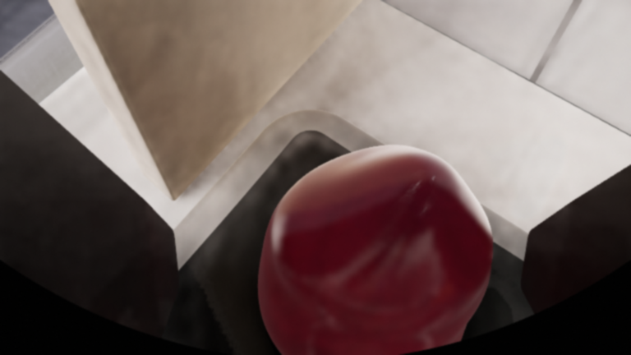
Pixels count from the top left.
Compared with the spot at (578, 253), is the spot at (229, 200) closer to the camera? Answer: No.
The spot at (504, 297) or the spot at (89, 119): which one is farther away from the camera? Answer: The spot at (89, 119).
How far does the camera sit from the spot at (490, 133) in inches? Answer: 5.5 inches.
Any idea how far the spot at (578, 253) is from the spot at (134, 61) in inches? Answer: 2.8 inches.
